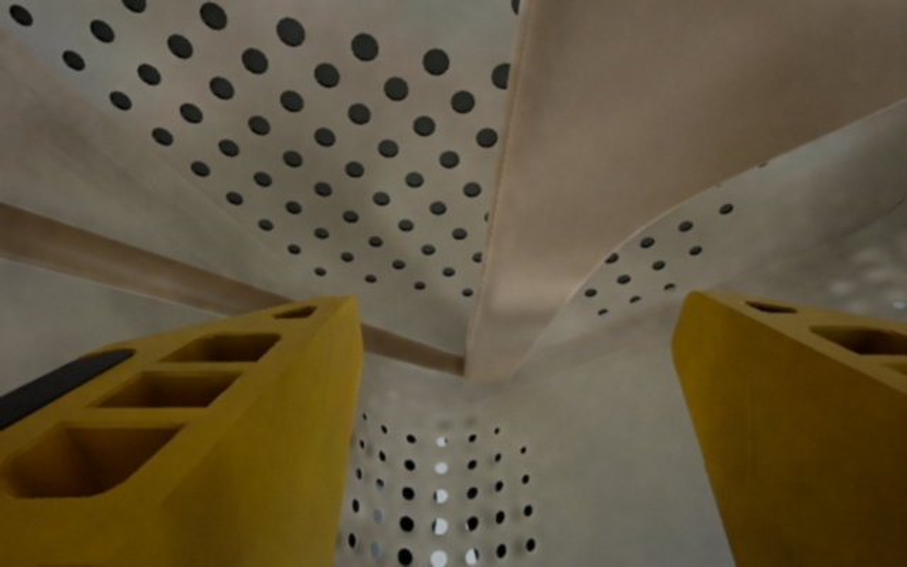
Q1. the spot at pixel column 902, row 284 less than 7 centimeters from the end effector fingertips
(yes/no)
A1. No.

Q2. Quick one: lateral offset from the jaws to the spot at pixel column 201, row 12? Answer in a sentence.
A2. The lateral move that lines the hand up with the spot at pixel column 201, row 12 is 7.9 centimeters left.

Q3. How far does the hand need to go straight ahead to be even with the spot at pixel column 201, row 12? Answer in a sentence.
A3. The remaining forward travel before the fingers are even with the spot at pixel column 201, row 12 is 8.1 centimeters.

Q4. Robot, how far are your fingertips from the spot at pixel column 85, row 292? Answer in a sentence.
A4. Distance from the claw tips to the spot at pixel column 85, row 292 is estimated at 12.4 centimeters.

